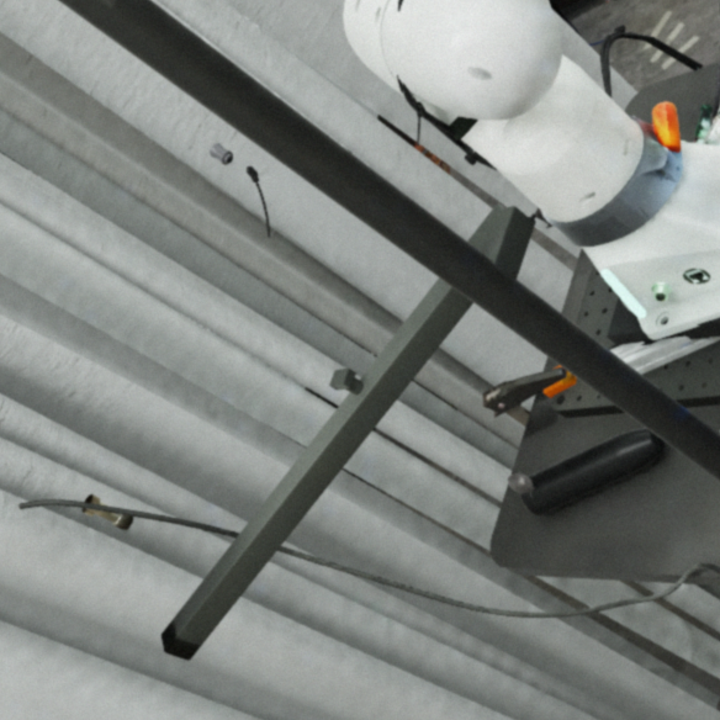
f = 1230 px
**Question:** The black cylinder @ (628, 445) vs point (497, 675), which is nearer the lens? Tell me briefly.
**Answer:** It looks like the black cylinder @ (628, 445) is nearer.

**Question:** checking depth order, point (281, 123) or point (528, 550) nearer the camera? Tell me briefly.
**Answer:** That would be point (281, 123).

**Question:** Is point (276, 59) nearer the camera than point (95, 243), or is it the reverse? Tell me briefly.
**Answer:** It's point (95, 243).

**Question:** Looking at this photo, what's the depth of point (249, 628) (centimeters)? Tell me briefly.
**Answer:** The depth is 115.8 cm.

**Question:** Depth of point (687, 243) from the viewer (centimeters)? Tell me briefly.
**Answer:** I'd estimate 105.2 cm.

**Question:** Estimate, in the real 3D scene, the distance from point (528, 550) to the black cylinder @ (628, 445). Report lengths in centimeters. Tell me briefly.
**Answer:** Approximately 15.9 cm.

